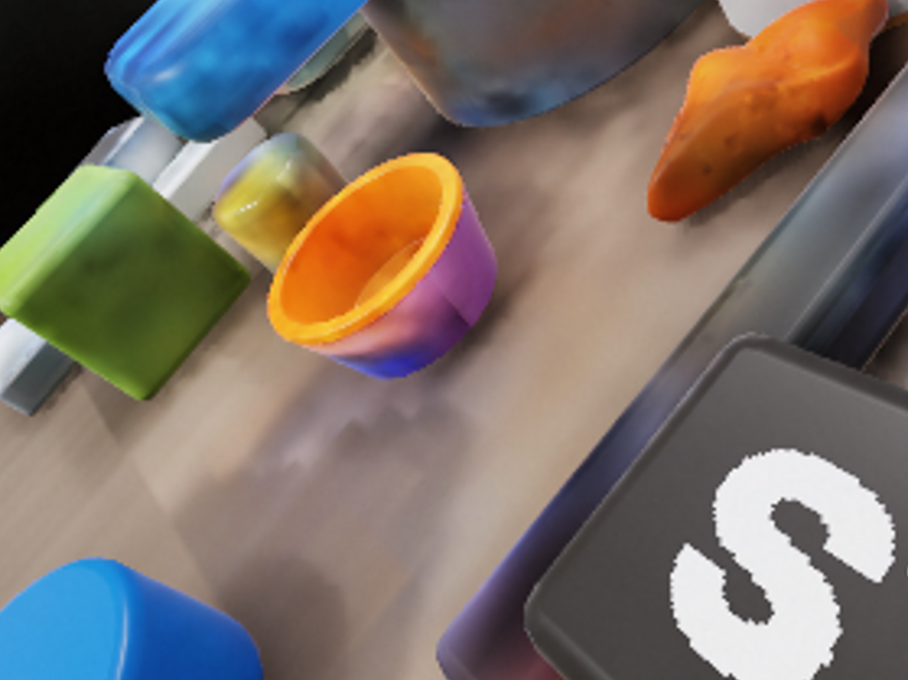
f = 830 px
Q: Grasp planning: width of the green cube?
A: ~6.4 centimetres
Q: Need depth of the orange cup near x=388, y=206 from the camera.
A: ~20.9 centimetres
